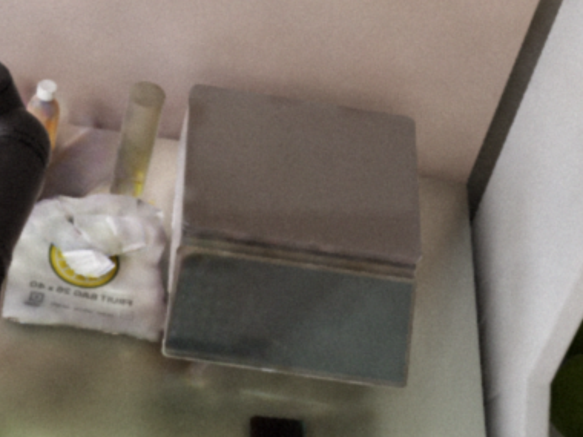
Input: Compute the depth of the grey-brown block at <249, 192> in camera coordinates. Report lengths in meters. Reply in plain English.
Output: From the viewpoint of this photo, the grey-brown block at <249, 192> is 2.62 m away.
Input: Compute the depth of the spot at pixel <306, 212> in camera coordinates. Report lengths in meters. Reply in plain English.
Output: From the viewpoint of this photo, the spot at pixel <306, 212> is 2.62 m away.
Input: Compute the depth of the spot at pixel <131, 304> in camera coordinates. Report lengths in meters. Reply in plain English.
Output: From the viewpoint of this photo, the spot at pixel <131, 304> is 2.63 m away.
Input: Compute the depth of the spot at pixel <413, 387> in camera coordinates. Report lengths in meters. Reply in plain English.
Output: From the viewpoint of this photo, the spot at pixel <413, 387> is 2.66 m away.
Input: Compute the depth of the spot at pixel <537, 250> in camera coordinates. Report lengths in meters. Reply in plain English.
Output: From the viewpoint of this photo, the spot at pixel <537, 250> is 2.61 m away.
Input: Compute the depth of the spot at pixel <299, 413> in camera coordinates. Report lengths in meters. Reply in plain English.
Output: From the viewpoint of this photo, the spot at pixel <299, 413> is 2.59 m away.
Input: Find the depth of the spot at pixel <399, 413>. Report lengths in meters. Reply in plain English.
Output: Looking through the camera, the spot at pixel <399, 413> is about 2.63 m away.
